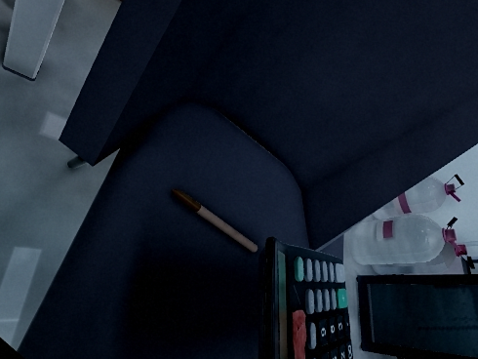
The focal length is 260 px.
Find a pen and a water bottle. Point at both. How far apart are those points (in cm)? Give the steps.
Pen: pixel (210, 216), depth ≈ 28.7 cm
Water bottle: pixel (406, 230), depth ≈ 136.1 cm
Offset in the image plane ≈ 76.4 cm
Depth offset = 136.1 - 28.7 = 107.4 cm
Distance = √(offset in the image plane² + depth offset²) = √(76.4² + 107.4²) = 131.8 cm
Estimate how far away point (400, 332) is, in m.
1.324
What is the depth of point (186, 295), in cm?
25.9
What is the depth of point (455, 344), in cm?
117.1
